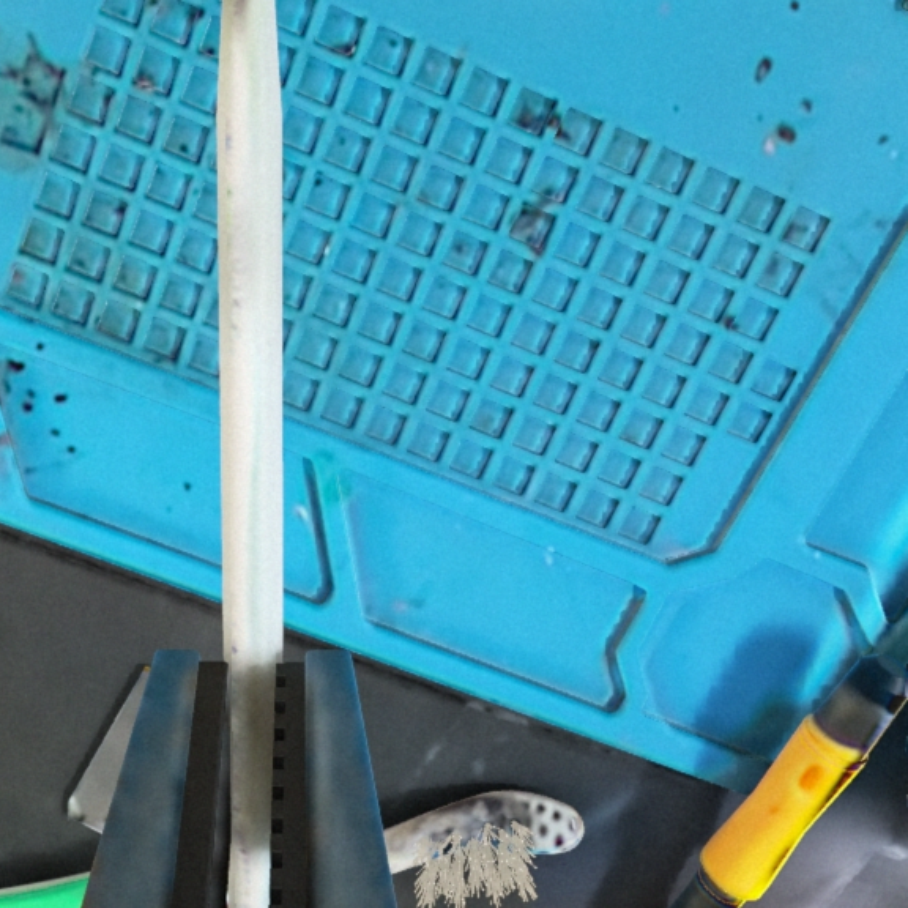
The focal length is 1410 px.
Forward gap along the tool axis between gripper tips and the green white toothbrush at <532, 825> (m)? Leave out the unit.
0.094
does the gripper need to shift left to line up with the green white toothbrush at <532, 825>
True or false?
false
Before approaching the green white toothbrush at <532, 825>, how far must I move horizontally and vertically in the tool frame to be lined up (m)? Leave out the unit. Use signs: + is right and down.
0.049, 0.092
